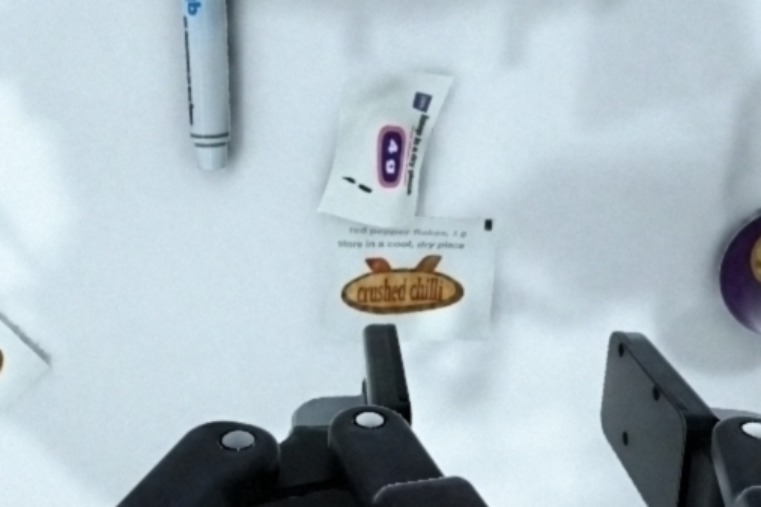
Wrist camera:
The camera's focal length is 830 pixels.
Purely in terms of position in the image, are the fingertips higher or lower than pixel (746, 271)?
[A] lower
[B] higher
A
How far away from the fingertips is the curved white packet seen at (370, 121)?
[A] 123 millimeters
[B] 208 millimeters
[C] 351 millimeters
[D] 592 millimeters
A
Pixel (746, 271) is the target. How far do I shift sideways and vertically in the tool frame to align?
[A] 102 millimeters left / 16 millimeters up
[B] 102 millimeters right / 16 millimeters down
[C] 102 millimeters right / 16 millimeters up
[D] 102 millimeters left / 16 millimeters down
B
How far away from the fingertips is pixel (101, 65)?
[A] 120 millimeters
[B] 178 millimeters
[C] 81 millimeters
B
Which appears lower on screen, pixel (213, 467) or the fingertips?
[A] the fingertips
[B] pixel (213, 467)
B
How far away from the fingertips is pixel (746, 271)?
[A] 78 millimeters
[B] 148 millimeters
B
